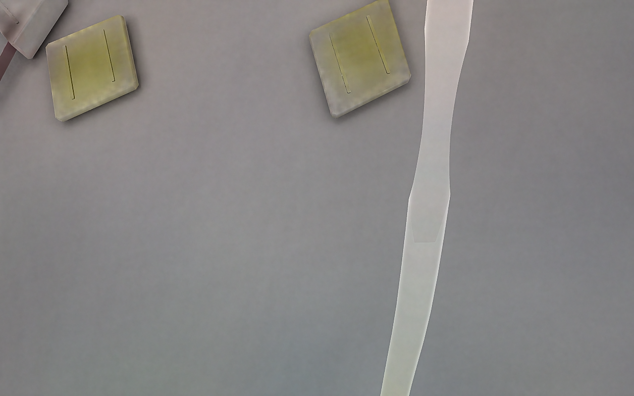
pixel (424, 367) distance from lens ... 70 mm.
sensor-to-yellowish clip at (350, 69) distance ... 90 mm.
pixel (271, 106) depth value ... 91 mm.
